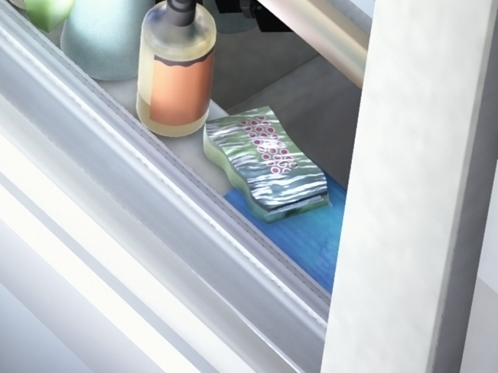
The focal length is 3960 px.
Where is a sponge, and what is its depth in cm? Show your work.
Position in the image: (291, 190)
Opposite edges: (237, 188), (294, 144)
Size in the image = √((294 - 237)² + (188 - 144)²) = 72 px
Real size ≈ 6.6 cm
Distance = focal length · real size / size in the image = 3960 · 6.6 / 72 = 363.0 cm
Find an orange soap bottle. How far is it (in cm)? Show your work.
Position in the image: (176, 89)
Opposite edges: (138, 65), (212, 72)
Size in the image = √((212 - 138)² + (72 - 65)²) = 74 px
Real size ≈ 6.5 cm
Distance = focal length · real size / size in the image = 3960 · 6.5 / 74 = 347.8 cm
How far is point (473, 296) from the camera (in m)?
2.999
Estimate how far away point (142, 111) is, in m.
3.515
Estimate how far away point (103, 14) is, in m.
3.519
